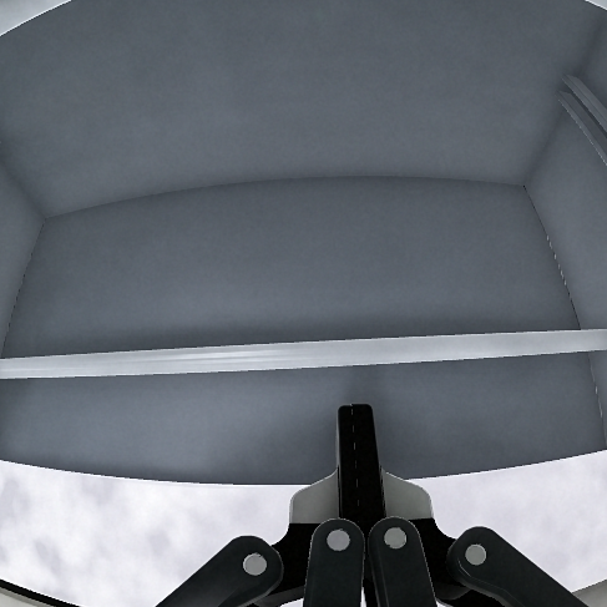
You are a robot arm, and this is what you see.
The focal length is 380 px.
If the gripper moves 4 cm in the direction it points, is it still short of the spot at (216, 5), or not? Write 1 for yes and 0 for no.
1
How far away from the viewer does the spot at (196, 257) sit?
15.2 cm
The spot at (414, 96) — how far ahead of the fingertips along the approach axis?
8.9 cm
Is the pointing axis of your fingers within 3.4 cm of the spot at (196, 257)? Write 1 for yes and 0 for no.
0
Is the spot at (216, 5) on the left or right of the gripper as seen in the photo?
Left
